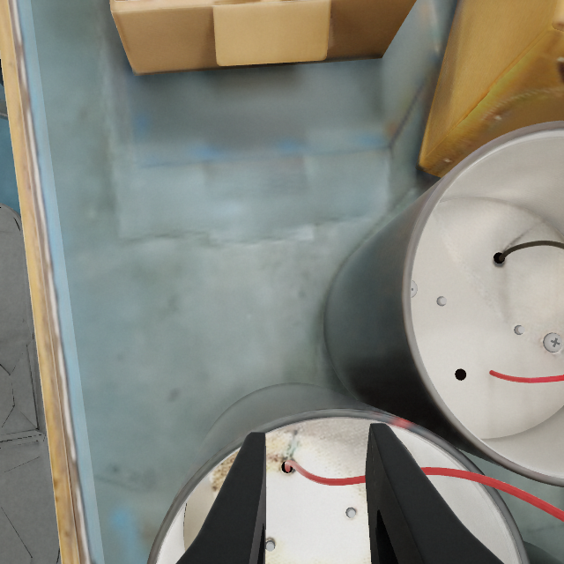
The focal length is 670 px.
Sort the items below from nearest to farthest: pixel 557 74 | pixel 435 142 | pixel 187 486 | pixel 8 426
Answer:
pixel 187 486
pixel 557 74
pixel 435 142
pixel 8 426

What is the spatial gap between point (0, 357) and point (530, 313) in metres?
0.763

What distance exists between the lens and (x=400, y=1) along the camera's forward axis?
11.14 inches

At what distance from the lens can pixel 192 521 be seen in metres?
0.231

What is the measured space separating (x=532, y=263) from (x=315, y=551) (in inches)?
5.13

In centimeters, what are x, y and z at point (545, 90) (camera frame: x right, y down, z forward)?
(8.6, -6.3, 21.8)

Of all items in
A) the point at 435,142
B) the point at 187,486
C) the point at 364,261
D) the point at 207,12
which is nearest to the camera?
the point at 187,486

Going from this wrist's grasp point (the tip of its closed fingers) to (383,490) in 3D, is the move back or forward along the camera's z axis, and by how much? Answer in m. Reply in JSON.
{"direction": "back", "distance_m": 0.021}

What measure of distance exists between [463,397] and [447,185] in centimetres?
9.9

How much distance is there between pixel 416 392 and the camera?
178 mm

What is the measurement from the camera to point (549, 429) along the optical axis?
231mm

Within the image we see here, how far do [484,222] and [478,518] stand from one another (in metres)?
0.110

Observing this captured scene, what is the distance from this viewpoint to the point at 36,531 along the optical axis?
0.833 metres

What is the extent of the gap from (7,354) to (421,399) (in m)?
0.784

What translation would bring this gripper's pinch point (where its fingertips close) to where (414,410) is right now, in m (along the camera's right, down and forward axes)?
(0.033, 0.006, 0.071)

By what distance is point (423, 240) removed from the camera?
246 mm

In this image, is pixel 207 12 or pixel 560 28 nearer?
pixel 560 28

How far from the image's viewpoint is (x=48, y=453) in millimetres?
843

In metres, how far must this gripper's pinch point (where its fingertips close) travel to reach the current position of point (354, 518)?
0.123

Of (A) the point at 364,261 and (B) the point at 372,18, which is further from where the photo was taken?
(B) the point at 372,18

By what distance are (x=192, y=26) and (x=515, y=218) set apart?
0.157m

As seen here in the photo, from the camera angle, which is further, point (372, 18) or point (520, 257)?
point (372, 18)

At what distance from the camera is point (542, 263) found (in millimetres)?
247

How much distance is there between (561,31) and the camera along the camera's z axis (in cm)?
18.6

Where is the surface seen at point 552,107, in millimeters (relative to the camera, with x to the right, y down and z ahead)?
(92, -60, 227)

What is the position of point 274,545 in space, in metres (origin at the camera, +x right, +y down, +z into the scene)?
(-0.003, 0.092, 0.232)

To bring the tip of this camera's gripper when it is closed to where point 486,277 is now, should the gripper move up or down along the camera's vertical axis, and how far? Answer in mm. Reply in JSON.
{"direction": "up", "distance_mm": 34}
